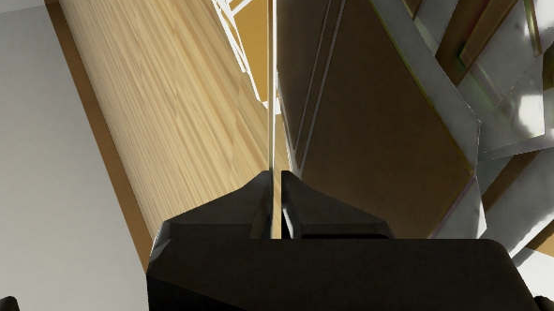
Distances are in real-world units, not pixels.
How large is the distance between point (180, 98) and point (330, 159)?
3.138ft

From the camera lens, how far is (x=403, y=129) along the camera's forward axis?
9.01 inches

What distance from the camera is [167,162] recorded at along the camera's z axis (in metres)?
1.617

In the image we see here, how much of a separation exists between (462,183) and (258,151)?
0.674 m

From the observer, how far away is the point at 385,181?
0.250 metres

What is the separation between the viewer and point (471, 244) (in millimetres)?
110

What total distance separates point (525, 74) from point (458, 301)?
4.18 inches

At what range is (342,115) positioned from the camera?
0.950 feet

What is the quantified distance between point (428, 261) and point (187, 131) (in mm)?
1186

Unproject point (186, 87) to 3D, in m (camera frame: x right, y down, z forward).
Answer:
(-0.186, -0.139, 1.157)

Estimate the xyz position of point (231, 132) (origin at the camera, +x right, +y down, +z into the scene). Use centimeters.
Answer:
(-7.8, -3.9, 96.2)

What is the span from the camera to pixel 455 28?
206mm

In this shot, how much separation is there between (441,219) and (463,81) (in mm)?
52

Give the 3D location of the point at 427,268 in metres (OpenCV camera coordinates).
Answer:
(0.028, 0.021, 0.105)

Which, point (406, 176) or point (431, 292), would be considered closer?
point (431, 292)

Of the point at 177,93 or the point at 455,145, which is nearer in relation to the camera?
the point at 455,145

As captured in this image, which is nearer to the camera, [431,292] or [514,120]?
[431,292]

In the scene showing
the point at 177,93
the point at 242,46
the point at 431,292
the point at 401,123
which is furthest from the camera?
the point at 177,93

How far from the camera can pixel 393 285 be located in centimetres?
10.3

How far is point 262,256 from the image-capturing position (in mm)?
108

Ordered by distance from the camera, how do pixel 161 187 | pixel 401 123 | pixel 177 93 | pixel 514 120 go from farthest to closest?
1. pixel 161 187
2. pixel 177 93
3. pixel 401 123
4. pixel 514 120

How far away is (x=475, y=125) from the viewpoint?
0.606ft

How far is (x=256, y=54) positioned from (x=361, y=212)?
1.938 ft
